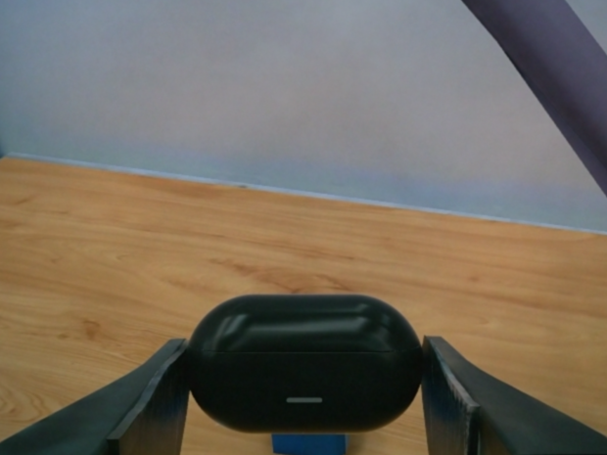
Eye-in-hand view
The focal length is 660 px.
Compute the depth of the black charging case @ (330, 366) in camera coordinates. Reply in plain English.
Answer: Approximately 18.0 cm.
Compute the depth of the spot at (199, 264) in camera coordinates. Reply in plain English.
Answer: Approximately 57.1 cm.
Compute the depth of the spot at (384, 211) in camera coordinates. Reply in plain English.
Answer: Approximately 63.2 cm.
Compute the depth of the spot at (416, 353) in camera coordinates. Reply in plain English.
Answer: Approximately 18.5 cm.
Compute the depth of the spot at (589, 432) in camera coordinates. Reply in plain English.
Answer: Approximately 13.1 cm.
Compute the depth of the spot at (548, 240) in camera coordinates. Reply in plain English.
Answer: Approximately 57.7 cm.
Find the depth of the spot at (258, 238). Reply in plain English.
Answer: Roughly 60.3 cm.
